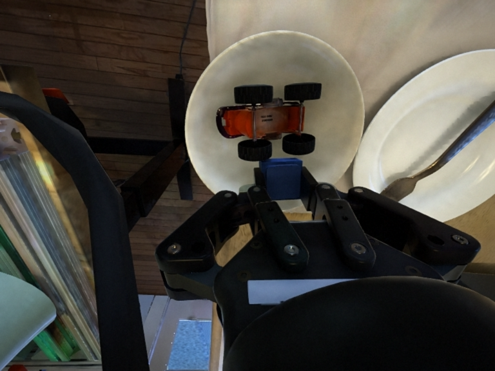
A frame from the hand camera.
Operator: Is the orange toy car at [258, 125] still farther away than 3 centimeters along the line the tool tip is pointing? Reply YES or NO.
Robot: NO.
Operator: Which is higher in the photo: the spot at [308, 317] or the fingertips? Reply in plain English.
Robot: In the photo, the fingertips appear higher than the spot at [308, 317].
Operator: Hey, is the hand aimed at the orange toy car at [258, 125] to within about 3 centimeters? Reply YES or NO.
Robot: NO.
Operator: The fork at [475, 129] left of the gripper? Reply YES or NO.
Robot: NO.
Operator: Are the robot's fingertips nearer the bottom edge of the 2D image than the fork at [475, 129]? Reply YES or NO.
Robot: YES.
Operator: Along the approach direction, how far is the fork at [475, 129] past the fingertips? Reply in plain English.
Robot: The approach depth from the fingertips to the fork at [475, 129] is about 20 millimeters.
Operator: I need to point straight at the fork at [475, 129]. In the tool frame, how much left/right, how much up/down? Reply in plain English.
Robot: To line the gripper up with the fork at [475, 129] in its own frame, it should move 178 millimeters right and 35 millimeters up.
